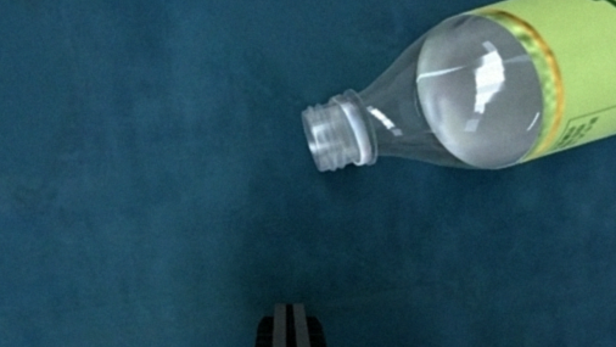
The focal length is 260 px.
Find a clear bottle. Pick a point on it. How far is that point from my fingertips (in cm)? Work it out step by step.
Where the fingertips would meet: pixel (289, 334), depth ≈ 11.7 cm
Clear bottle: pixel (462, 104), depth ≈ 7.9 cm
Ahead = object depth − fingertip depth = 7.9 − 11.7 = -3.8 cm
Right of the fingertips ≈ 5.2 cm
Down from the fingertips ≈ -9.9 cm
Distance = √(ahead² + right² + down²) = √((-3.8)² + 5.2² + (-9.9)²) = 11.8 cm
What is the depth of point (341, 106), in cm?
9.2
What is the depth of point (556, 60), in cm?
7.3
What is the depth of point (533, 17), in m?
0.08
